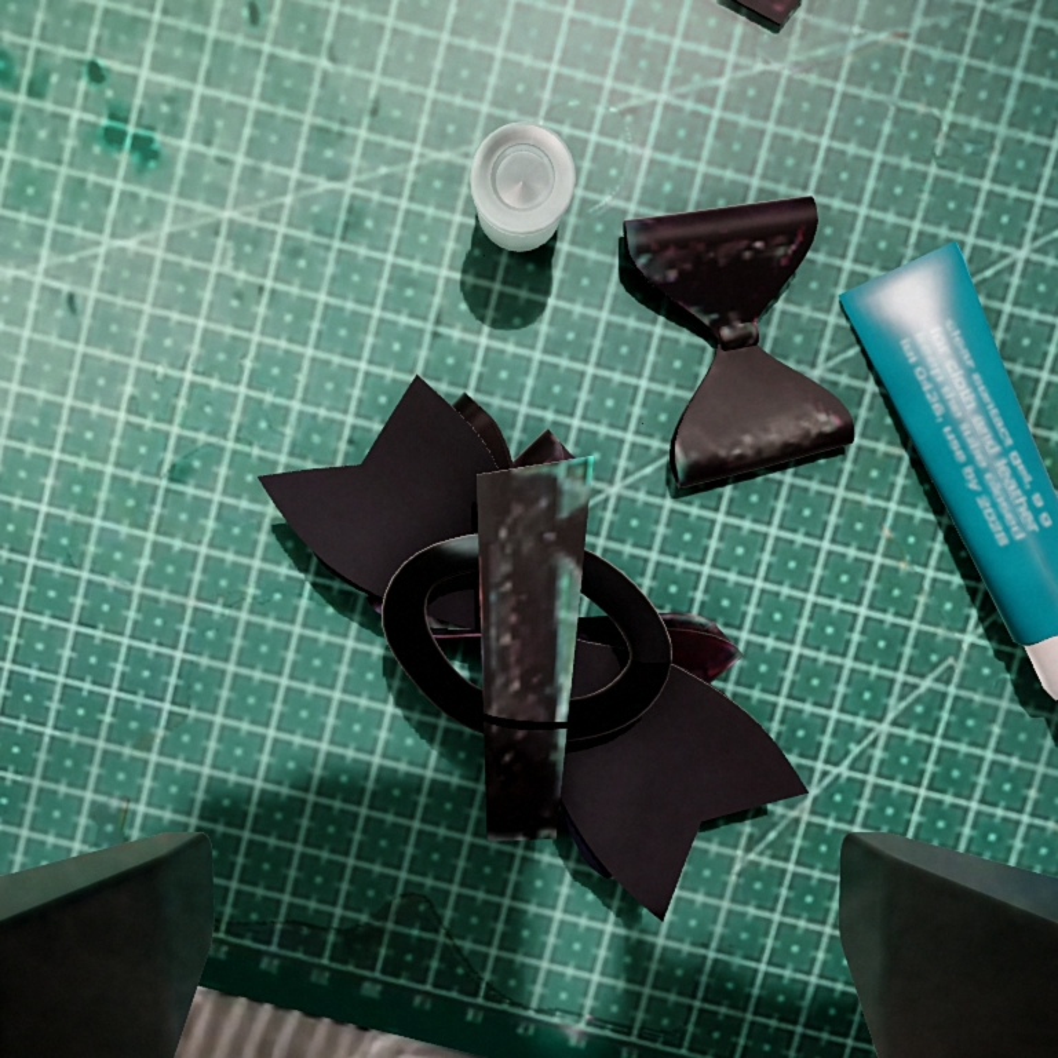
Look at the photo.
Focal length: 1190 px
Looking at the picture, what's the actual width of the white glue cap? I need it in centimeters.
Answer:
1.6 centimeters
Range to the short black glitter strip at (526,634)? I need it in centimeters.
Answer:
18.8 centimeters
